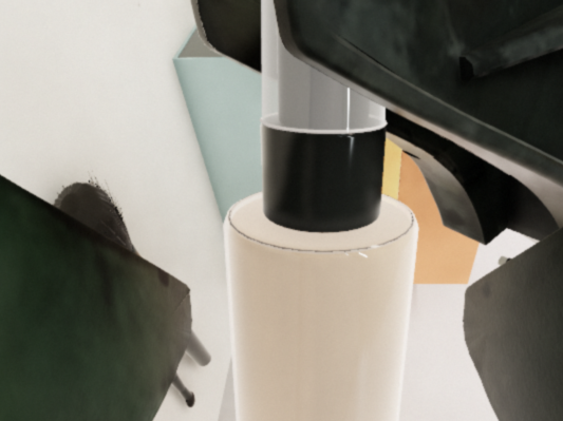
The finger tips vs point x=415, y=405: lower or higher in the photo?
higher

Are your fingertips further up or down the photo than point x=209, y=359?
up

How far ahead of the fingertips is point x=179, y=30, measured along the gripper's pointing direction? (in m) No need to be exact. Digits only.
0.23

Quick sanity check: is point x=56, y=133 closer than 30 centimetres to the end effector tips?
yes

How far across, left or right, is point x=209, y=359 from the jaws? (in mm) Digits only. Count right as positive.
-87

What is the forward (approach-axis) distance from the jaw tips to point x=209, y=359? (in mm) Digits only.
169

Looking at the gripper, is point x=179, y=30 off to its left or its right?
left

